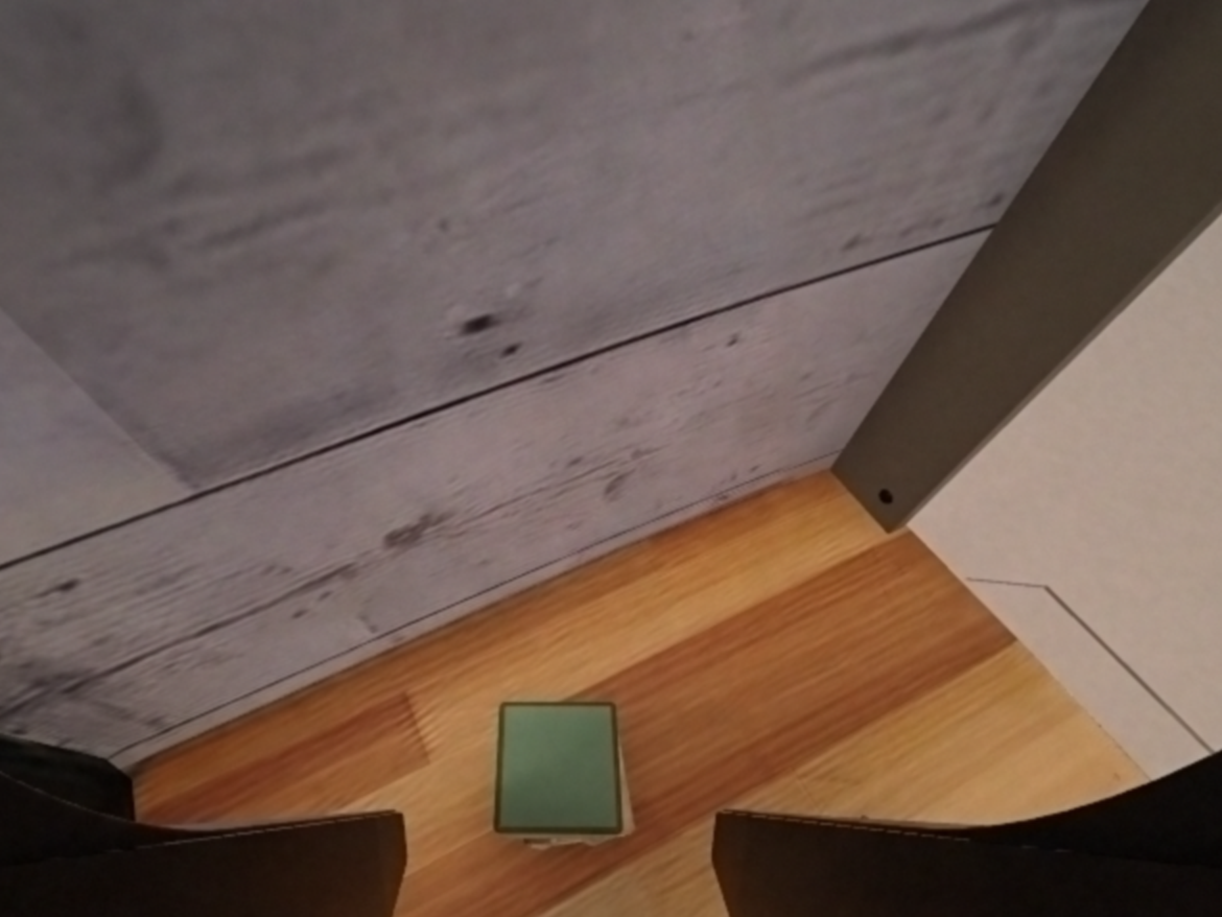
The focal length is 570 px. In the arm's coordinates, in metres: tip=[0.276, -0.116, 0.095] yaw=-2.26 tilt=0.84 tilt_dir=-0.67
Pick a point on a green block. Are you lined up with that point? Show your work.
Green block: at (545, 797)
Where the gripper would land if lowered straight down: (560, 847)
Error right in the picture ≈ -0.003 m
Error up in the picture ≈ 0.008 m
Picture right, in the arm's axes = (cos(yaw), sin(yaw)) = (cos(-2.26), sin(-2.26)) = (-0.636, -0.772)
Picture up, in the arm's axes = (-sin(yaw), cos(yaw)) = (0.772, -0.636)
Move = error right · picture right + error up · picture up = -0.003 · (-0.636, -0.772) + 0.008 · (0.772, -0.636) = (0.008, -0.003) m
New position = tip + move = (0.276, -0.116) + (0.008, -0.003) = (0.284, -0.119) m
Distance to move = √(0.008² + (-0.003)²) = 0.009 m
Lined up (within 0.02 m)? 0.009 < 0.02, so yes
